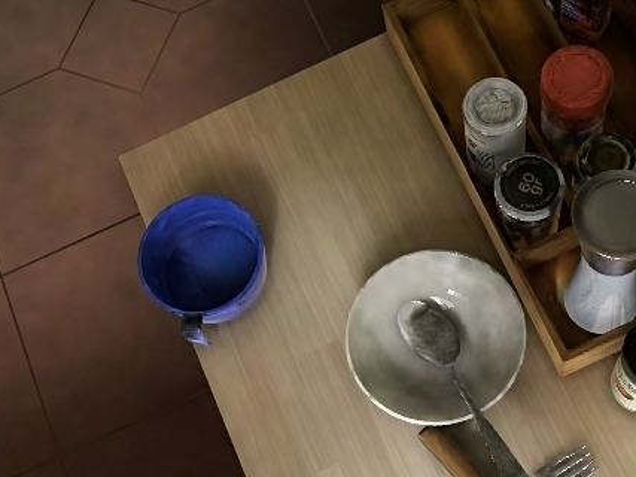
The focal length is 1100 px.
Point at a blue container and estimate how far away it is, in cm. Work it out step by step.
Pixel: (221, 270)
Edges: (157, 216), (248, 307)
Size in the image = √((248 - 157)² + (307 - 216)²) = 129 px
Actual size ≈ 11.0 cm
Depth = focal length × actual size / size in the image = 1100 × 11.0 / 129 = 93.8 cm
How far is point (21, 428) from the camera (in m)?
1.927
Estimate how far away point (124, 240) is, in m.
2.018
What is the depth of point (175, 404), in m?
1.904
